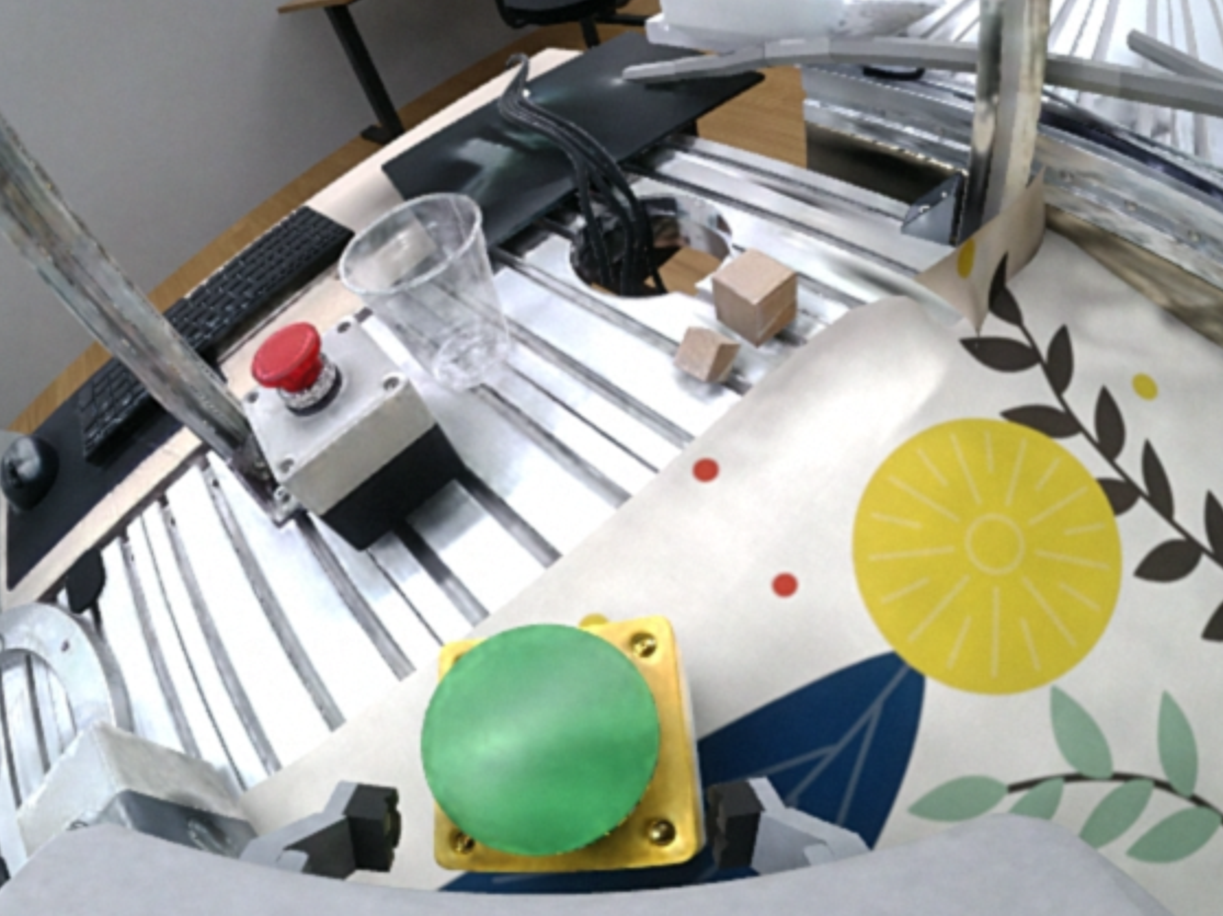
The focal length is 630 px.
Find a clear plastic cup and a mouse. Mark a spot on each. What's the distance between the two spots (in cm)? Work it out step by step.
Clear plastic cup: at (408, 261), depth ≈ 34.2 cm
Mouse: at (31, 472), depth ≈ 39.2 cm
Difference across the image ≈ 36.7 cm
Depth difference = 39.2 - 34.2 = 5.0 cm
Straight-line distance = √(difference across the image² + depth difference²) = √(36.7² + 5.0²) = 37.0 cm
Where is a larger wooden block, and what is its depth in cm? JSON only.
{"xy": [746, 288], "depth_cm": 28.9}
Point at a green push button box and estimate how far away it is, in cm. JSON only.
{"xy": [538, 743], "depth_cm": 12.9}
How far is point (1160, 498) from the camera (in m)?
0.17
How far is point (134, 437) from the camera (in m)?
0.41
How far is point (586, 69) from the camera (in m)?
0.55
